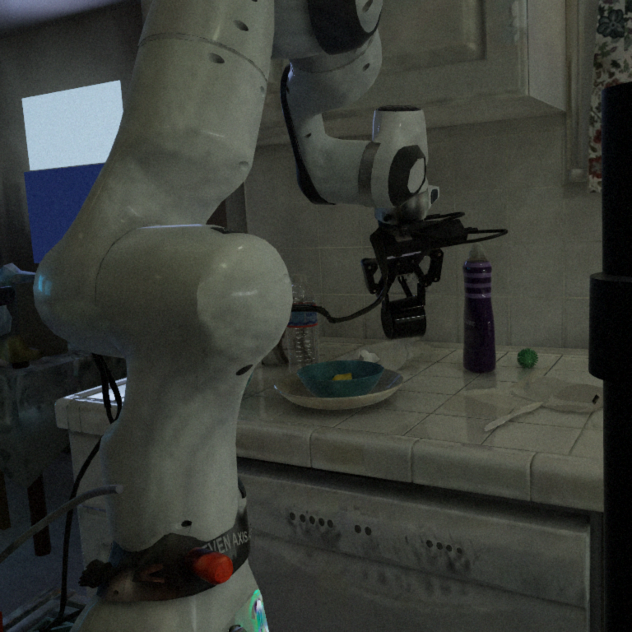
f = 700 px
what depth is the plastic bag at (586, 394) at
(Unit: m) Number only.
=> 1.133
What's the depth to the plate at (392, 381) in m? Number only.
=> 1.206
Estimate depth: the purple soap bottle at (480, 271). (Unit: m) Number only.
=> 1.278
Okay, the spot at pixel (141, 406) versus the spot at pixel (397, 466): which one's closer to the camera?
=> spot at pixel (141, 406)
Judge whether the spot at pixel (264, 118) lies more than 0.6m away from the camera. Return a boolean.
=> True
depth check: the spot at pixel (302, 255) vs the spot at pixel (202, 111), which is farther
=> spot at pixel (302, 255)
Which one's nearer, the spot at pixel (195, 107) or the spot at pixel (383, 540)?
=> spot at pixel (195, 107)
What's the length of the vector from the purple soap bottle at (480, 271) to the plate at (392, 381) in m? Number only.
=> 0.267
